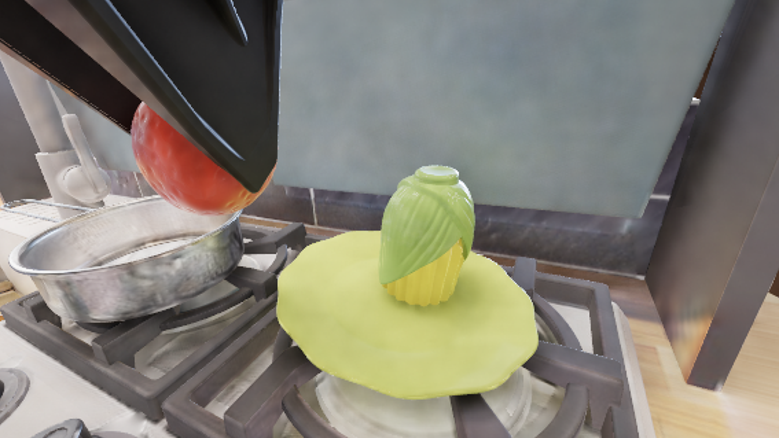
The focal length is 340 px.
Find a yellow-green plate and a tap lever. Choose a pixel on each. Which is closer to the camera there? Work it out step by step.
Yellow-green plate: at (374, 353), depth ≈ 10.8 cm
Tap lever: at (92, 187), depth ≈ 32.5 cm
Depths: 10.8 < 32.5
Closer: yellow-green plate
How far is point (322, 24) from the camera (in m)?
0.18
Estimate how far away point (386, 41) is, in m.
0.17
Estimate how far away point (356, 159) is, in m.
0.22
